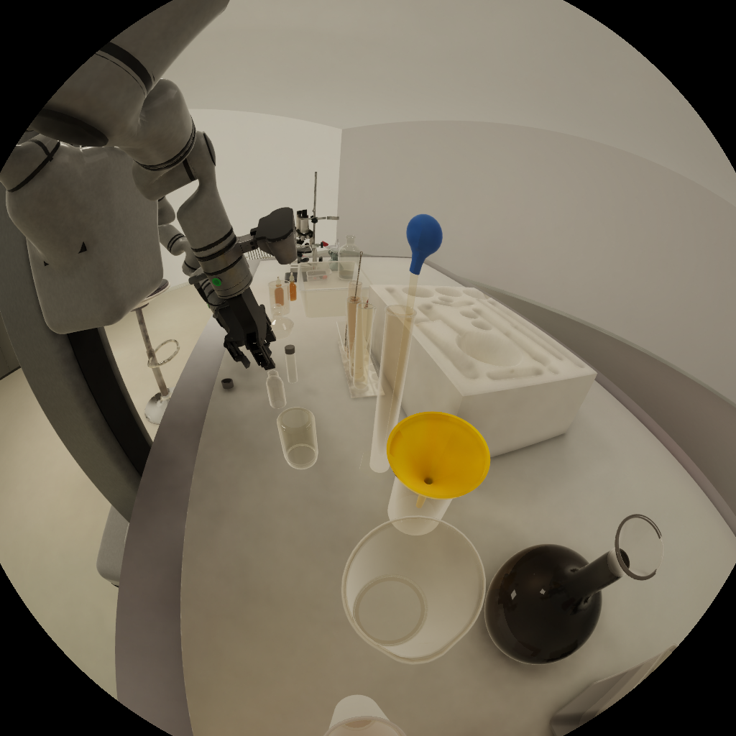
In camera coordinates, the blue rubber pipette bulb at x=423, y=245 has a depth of 23.2 centimeters.
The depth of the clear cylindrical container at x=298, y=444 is 37.3 centimeters.
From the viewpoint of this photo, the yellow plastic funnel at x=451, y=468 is 30.4 centimeters away.
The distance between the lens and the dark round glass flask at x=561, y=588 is 17.1 centimeters.
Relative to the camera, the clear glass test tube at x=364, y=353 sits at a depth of 52.3 centimeters.
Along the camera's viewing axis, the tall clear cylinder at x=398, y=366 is 30.8 centimeters out.
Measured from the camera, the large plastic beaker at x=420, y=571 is 25.0 centimeters away.
